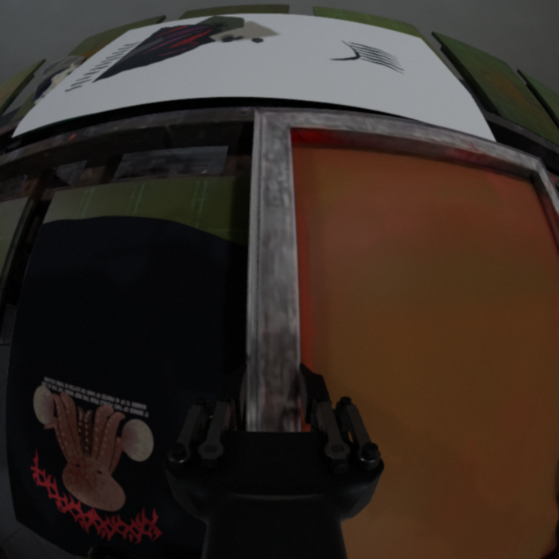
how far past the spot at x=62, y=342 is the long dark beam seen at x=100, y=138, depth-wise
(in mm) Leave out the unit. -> 85
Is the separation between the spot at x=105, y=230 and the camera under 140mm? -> no
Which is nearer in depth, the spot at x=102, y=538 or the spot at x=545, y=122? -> spot at x=102, y=538
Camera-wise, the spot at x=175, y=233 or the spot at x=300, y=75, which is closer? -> spot at x=175, y=233
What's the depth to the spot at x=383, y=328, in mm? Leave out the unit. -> 232
